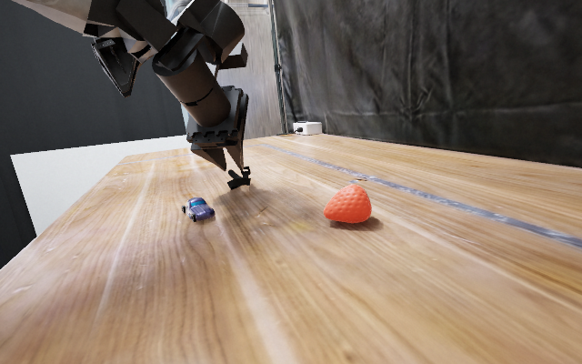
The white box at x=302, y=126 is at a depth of 1.20 metres.
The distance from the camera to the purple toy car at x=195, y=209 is 0.38 metres.
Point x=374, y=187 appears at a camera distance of 0.45 metres.
